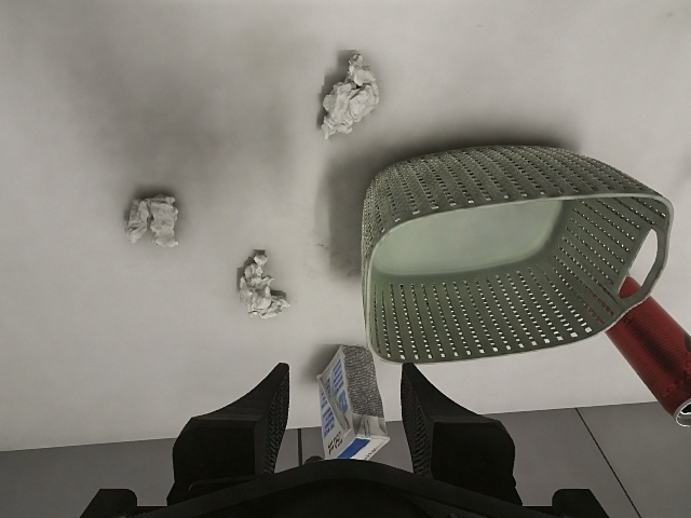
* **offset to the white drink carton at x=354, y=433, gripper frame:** Right: 0.009 meters; down: 0.148 meters; forward: 0.156 meters
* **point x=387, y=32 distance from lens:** 0.277 meters
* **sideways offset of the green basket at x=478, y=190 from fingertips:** Right: 0.084 meters
